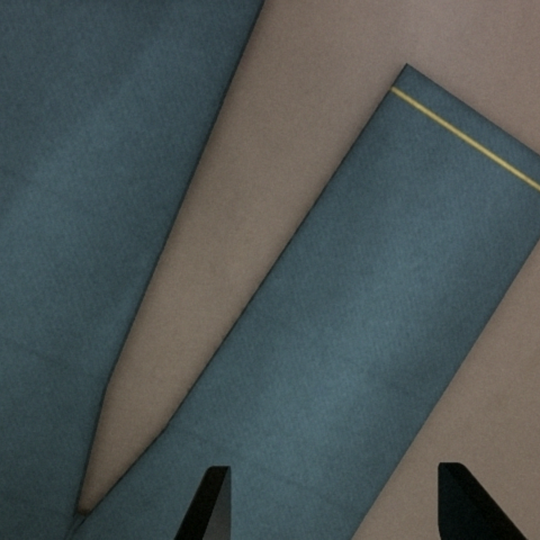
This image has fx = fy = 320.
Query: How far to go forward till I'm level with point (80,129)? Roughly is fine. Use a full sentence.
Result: The axial distance from the jaws to point (80,129) is 7 cm.
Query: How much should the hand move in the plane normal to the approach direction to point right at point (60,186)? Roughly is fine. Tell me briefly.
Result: You'd move 13 cm left and 11 cm up.
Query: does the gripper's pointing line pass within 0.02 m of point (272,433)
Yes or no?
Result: No.
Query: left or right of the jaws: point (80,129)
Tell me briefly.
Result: Measured against the claw, point (80,129) lies left.
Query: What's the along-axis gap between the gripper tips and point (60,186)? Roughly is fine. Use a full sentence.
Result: Moving straight along its axis, the tool tip reaches the level of point (60,186) after 7 cm.
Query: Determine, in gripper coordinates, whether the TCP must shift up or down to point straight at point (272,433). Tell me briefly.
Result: It's down in the gripper's frame.
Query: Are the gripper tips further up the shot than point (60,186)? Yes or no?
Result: No.
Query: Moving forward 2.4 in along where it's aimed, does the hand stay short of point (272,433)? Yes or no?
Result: Yes.
